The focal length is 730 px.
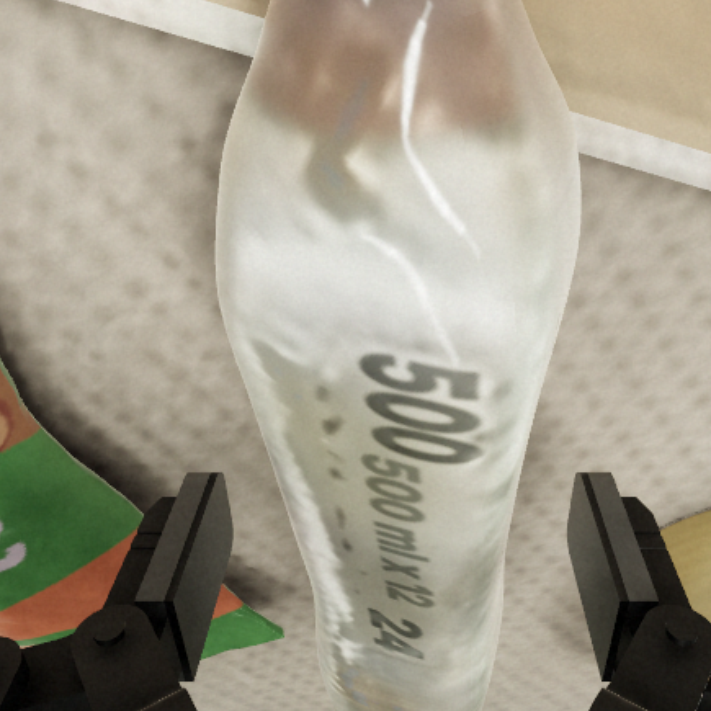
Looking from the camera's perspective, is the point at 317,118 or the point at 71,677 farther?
the point at 71,677

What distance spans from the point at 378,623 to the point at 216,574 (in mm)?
37

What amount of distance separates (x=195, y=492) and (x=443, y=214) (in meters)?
0.090

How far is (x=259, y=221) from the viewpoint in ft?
0.298

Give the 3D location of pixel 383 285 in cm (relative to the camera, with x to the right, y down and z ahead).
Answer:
(0.3, -0.8, 8.8)

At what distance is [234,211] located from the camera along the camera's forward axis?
0.308 feet

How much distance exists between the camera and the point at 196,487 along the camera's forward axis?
0.150 meters

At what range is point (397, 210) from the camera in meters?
0.083

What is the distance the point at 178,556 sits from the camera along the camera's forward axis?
0.134 meters

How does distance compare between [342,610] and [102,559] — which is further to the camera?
[102,559]

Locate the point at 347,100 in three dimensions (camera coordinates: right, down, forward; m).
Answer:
(-0.001, -0.027, 0.080)

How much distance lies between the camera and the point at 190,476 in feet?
0.504

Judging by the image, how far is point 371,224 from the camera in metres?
0.084

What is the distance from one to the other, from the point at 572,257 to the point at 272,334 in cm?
4.3

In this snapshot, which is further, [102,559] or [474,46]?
[102,559]

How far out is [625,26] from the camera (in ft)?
0.363
